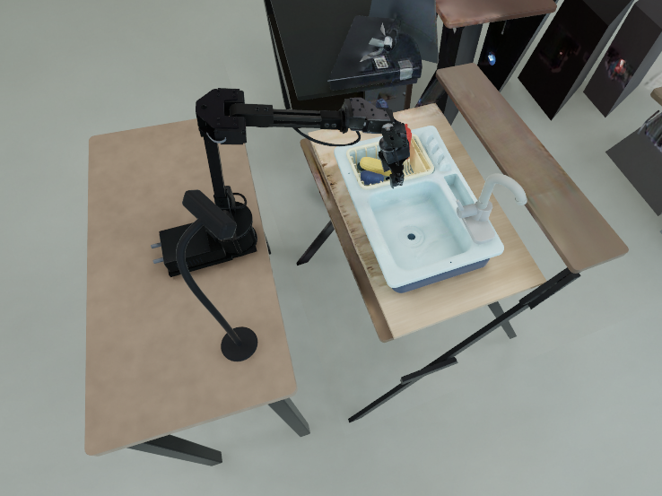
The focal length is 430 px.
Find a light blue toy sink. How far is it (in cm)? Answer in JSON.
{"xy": [448, 230], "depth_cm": 99.4}
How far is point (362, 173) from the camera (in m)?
1.012
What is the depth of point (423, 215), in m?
1.012
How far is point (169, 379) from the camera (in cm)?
83.3
